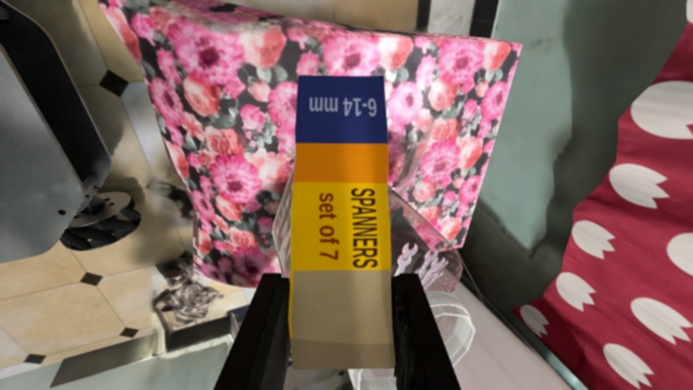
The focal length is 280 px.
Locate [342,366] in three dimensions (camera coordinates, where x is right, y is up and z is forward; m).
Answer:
(-0.001, -0.056, 0.092)

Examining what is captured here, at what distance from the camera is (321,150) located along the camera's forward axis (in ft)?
0.359

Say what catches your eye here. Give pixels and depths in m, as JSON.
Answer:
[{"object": "cardboard box", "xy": [341, 338], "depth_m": 0.095}, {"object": "crumpled patterned cloth", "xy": [178, 301], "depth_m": 1.071}]

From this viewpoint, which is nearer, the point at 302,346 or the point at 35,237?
the point at 302,346

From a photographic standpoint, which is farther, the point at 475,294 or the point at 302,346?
the point at 475,294

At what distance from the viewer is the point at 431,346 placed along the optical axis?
7.6 centimetres

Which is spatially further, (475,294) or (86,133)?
(475,294)

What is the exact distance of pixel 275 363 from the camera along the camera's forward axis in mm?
83

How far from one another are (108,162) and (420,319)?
86.3 centimetres

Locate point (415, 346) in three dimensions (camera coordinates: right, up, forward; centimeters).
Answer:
(1.9, -4.1, 7.8)

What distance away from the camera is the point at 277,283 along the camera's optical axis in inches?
3.85

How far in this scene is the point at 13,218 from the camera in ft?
1.793

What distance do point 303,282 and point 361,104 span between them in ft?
0.237

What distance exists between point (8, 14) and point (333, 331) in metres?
0.842

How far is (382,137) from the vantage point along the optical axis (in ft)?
0.363

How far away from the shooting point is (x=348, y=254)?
3.99 inches

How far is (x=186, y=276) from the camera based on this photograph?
1.052 meters
